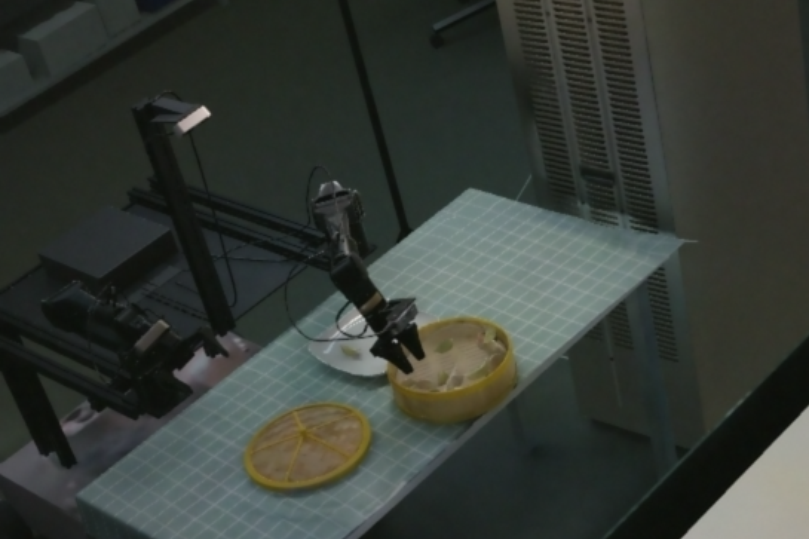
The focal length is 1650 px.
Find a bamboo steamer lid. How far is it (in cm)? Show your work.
Position in the image: (297, 452)
Opposite edges: (249, 477), (366, 419)
Apparent size = sqrt((366 - 249)^2 + (477 - 419)^2) = 131 px
Real size ≈ 26.0 cm
Depth = focal length * real size / apparent size = 1650 * 26.0 / 131 = 327.5 cm
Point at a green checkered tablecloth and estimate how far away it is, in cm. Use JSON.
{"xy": [178, 474], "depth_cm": 331.8}
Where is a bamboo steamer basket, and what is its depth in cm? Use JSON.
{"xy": [426, 406], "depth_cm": 326.1}
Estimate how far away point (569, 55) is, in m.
3.630
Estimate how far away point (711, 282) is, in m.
3.925
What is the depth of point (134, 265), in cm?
396.3
